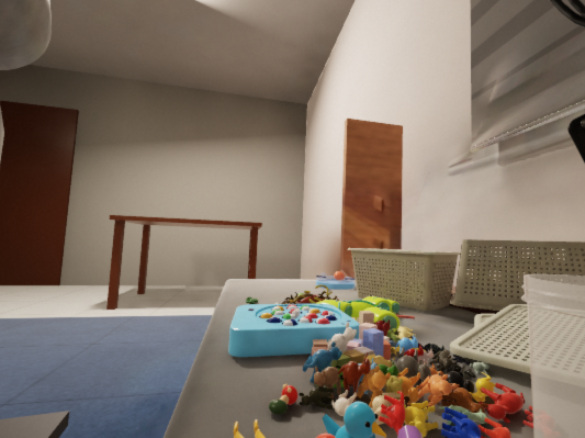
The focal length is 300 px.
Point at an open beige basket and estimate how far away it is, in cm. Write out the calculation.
Position in the image: (398, 267)
Edge pixels: (355, 277), (453, 281)
Span in pixels = √((453 - 355)² + (281 - 277)²) = 98 px
Actual span ≈ 25.4 cm
Distance = focal length · actual span / span in pixels = 300 · 25.4 / 98 = 77.8 cm
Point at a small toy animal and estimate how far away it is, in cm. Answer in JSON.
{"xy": [502, 403], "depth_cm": 26.5}
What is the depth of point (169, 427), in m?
0.249
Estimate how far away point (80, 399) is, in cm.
104.5
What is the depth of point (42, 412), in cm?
96.0
